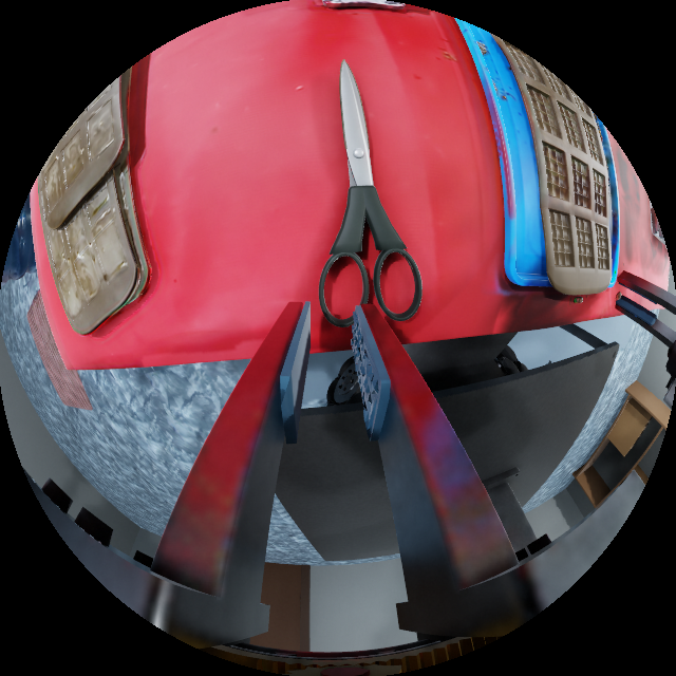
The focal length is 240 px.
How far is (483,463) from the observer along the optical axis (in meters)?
0.242

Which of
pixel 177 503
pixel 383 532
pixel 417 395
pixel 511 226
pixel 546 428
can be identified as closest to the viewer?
pixel 177 503

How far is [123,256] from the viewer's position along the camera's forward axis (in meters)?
0.089

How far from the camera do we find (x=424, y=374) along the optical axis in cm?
35.8

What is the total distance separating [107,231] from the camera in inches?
3.18

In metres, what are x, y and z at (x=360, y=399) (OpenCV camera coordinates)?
(0.035, 0.094, 0.350)

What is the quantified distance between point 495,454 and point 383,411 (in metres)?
0.310

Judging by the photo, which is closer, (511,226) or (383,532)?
(511,226)

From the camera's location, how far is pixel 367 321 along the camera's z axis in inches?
2.98

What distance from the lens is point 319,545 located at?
1.134 feet

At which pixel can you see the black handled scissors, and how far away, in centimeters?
[363, 185], 8.9 centimeters

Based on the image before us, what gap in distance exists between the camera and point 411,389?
4.2 cm

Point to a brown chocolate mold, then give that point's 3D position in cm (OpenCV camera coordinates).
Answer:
(569, 208), at (15.3, -8.6, 8.3)

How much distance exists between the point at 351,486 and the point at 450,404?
0.150 meters

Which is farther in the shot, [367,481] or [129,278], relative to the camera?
[367,481]

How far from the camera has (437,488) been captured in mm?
23

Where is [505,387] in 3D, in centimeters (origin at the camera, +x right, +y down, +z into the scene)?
(16.5, 4.8, 18.7)

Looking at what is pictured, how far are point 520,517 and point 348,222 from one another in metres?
0.421

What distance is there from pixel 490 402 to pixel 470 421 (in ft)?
0.093
